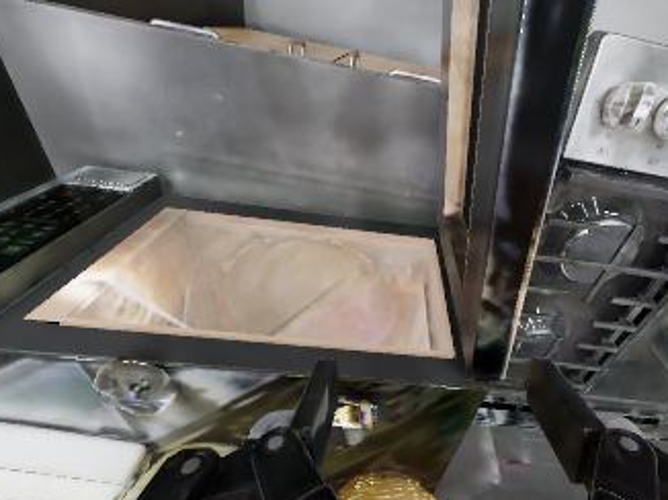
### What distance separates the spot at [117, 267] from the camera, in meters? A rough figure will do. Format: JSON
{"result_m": 0.41}

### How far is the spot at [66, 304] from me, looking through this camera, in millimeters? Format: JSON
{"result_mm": 360}

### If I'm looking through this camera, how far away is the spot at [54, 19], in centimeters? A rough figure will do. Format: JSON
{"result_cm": 47}

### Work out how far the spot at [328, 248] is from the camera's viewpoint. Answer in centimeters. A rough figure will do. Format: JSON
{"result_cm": 49}

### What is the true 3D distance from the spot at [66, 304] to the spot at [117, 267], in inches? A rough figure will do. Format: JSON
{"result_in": 2}

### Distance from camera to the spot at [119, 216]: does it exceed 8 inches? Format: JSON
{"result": true}

